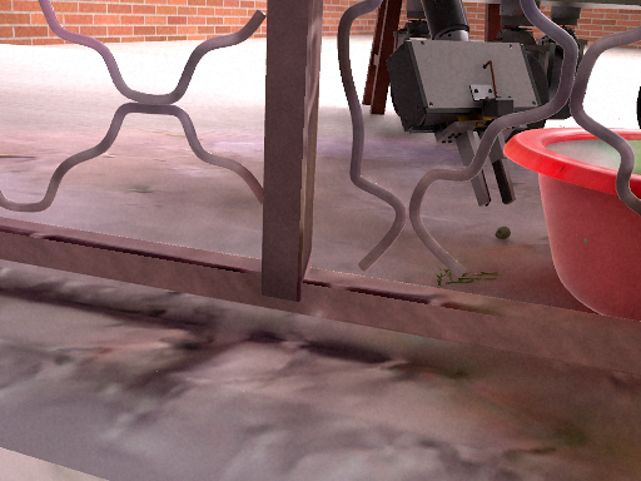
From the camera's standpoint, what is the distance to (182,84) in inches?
21.11

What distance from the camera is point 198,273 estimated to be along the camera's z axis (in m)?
0.584

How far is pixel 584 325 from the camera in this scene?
50.4cm

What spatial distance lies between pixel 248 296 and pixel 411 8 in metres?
1.032

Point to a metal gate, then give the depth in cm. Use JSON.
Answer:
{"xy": [600, 348], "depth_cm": 50.2}

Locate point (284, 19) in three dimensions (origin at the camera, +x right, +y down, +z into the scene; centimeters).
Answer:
(-2.2, -13.5, 48.6)

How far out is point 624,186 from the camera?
0.470m

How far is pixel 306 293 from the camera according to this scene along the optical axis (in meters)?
0.560

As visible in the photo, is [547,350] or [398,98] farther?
[398,98]

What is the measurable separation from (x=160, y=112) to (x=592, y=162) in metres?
0.429

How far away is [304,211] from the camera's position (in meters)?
0.534

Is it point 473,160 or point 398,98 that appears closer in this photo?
point 473,160

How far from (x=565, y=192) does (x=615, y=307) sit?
0.091 meters

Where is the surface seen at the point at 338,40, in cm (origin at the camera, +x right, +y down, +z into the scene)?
(1.1, -12.3, 49.0)

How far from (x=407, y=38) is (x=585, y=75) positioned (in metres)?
1.059

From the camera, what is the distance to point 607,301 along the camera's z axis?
0.582 m

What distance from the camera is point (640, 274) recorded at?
547 mm

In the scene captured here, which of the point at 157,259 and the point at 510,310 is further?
the point at 157,259
